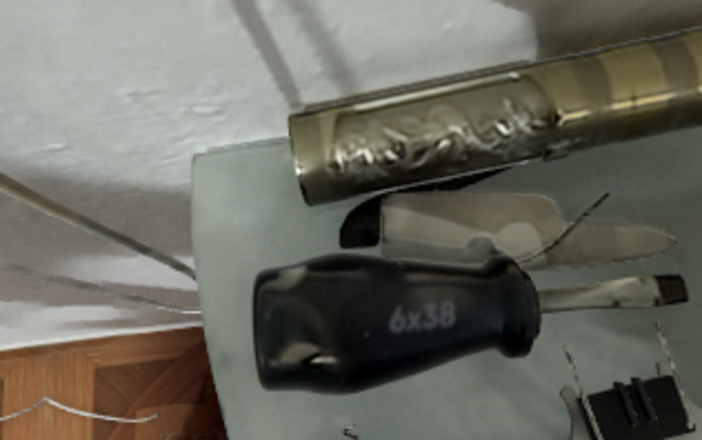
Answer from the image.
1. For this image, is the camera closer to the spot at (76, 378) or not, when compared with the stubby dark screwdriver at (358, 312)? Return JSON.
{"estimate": false}
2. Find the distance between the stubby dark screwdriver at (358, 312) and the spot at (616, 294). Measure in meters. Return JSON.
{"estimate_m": 0.058}
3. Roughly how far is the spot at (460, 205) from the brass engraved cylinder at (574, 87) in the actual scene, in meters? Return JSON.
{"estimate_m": 0.036}
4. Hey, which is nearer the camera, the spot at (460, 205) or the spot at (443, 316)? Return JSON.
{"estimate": "spot at (443, 316)"}
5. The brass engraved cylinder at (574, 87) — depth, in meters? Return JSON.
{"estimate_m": 0.108}
